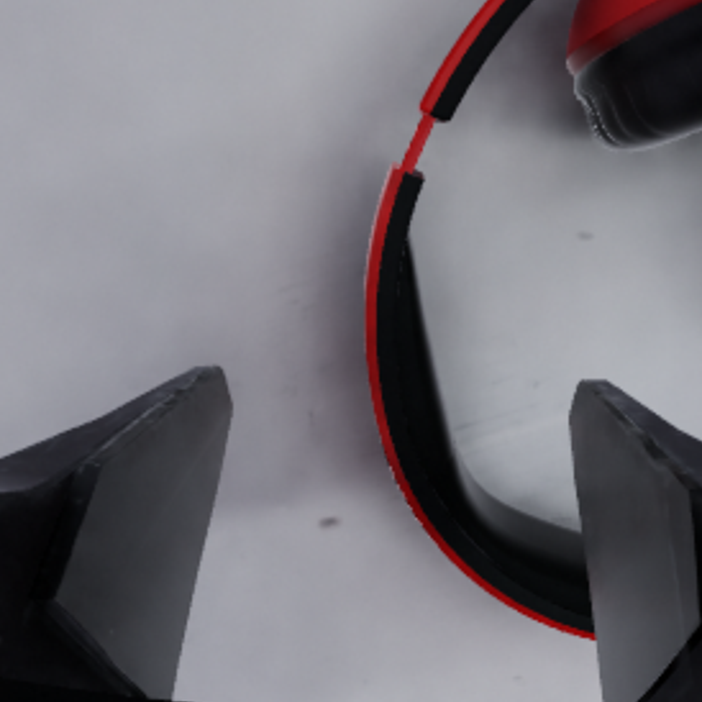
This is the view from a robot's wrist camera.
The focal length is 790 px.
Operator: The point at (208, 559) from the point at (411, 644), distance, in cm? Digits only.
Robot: 6.5
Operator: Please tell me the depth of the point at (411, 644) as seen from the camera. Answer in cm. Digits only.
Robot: 22.4
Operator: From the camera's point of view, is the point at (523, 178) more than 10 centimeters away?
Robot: Yes
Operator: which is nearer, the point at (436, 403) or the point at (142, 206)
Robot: point at (436, 403)
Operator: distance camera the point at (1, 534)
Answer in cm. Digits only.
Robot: 7.5
